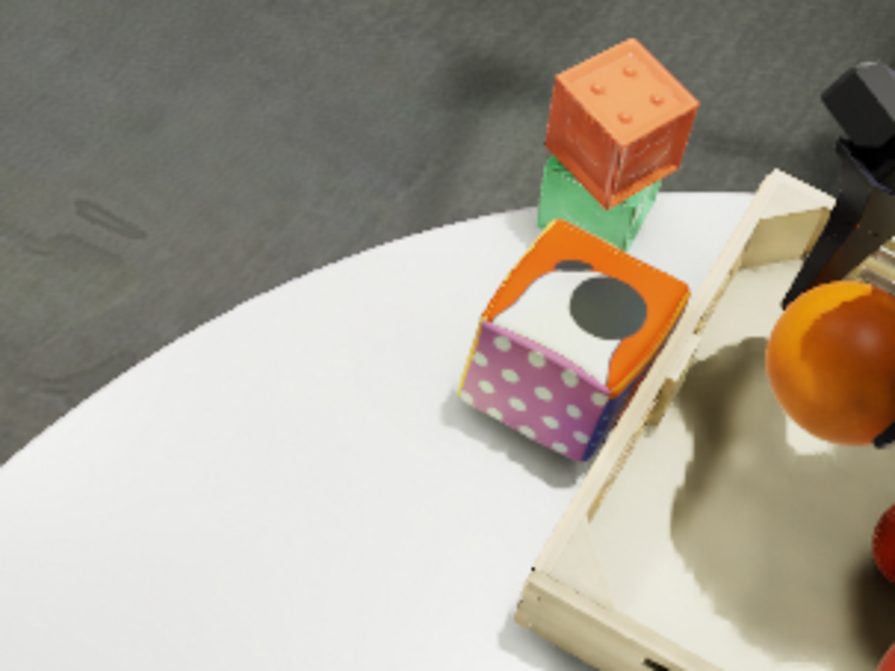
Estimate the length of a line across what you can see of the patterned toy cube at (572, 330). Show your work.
True size ≈ 10.5 cm
Endpoints: (518, 431), (618, 248)
Apparent size = √((618 − 518)² + (431 − 248)²) = 209 px
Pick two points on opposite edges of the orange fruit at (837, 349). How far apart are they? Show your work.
True size ≈ 6.6 cm
Endpoints: (797, 297), (894, 422)
Apparent size = √((894 − 797)² + (422 − 297)²) = 158 px
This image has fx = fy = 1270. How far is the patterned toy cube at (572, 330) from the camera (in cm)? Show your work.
Distance from the camera = focal length × true size ÷ apparent size = 1270 × 10.5 ÷ 209 = 63.8 cm
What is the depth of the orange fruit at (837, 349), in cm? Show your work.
Distance from the camera = focal length × true size ÷ apparent size = 1270 × 6.6 ÷ 158 = 53.1 cm
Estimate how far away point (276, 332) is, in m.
0.661
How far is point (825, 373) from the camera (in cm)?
51.6
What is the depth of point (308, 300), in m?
0.675
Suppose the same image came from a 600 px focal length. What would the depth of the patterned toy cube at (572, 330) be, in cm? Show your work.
Distance from the camera = focal length × true size ÷ apparent size = 600 × 10.5 ÷ 209 = 30.1 cm
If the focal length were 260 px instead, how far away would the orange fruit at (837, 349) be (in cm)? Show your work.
Distance from the camera = focal length × true size ÷ apparent size = 260 × 6.6 ÷ 158 = 10.9 cm
